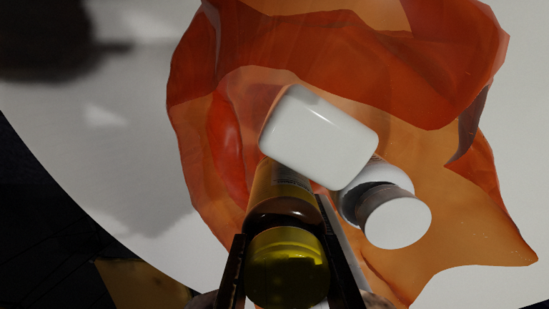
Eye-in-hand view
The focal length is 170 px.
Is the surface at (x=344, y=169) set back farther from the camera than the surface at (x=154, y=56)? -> no
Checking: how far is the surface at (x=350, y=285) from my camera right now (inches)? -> 2.6 inches
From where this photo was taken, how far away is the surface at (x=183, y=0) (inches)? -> 5.7 inches
